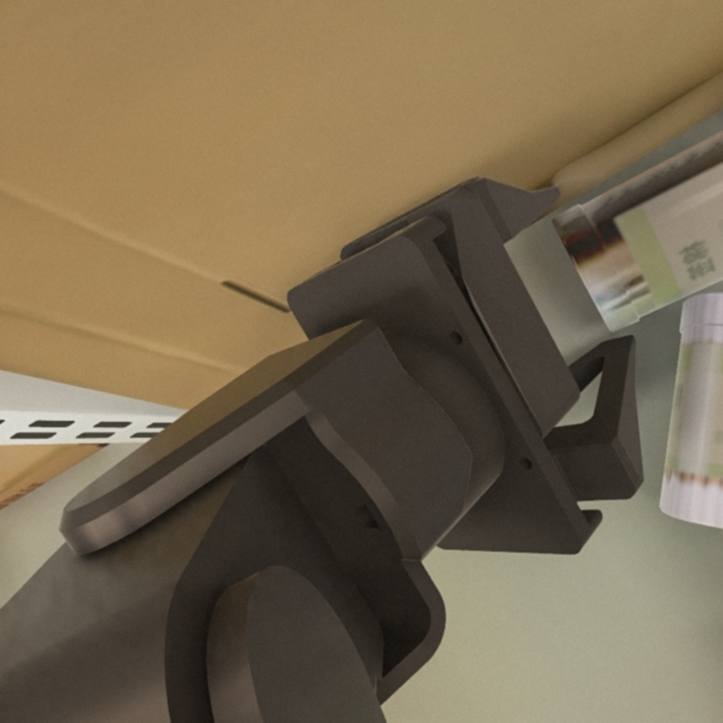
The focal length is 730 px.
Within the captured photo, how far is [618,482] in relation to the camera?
0.22 meters

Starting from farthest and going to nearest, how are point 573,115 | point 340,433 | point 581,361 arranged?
point 581,361 > point 573,115 > point 340,433

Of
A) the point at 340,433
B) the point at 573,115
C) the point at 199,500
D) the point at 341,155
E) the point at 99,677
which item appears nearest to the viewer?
the point at 99,677

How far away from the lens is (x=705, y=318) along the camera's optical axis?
0.24 metres

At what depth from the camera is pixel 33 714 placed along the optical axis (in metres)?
0.10

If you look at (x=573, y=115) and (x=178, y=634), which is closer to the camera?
(x=178, y=634)

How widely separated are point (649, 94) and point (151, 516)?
216 millimetres

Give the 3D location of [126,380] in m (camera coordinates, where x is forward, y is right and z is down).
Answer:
(0.294, -0.094, 0.008)

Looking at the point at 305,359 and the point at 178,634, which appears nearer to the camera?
the point at 178,634

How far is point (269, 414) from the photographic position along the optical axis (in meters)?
0.16

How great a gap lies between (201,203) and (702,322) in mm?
163

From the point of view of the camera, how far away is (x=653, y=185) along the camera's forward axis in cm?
24.4

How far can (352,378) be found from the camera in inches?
6.75

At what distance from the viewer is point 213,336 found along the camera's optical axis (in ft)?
0.95

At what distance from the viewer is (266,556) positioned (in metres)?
0.14

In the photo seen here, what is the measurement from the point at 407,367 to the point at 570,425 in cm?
7.5

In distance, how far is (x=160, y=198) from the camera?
0.20 metres

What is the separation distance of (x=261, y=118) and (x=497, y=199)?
6.8 centimetres

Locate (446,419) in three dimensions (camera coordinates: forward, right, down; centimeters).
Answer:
(17.8, 2.1, 1.4)

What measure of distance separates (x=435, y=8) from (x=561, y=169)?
11.3cm

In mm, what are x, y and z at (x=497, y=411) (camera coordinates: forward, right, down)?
(197, 37, 14)

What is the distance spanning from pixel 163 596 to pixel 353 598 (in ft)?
0.24

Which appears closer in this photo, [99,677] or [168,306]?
[99,677]
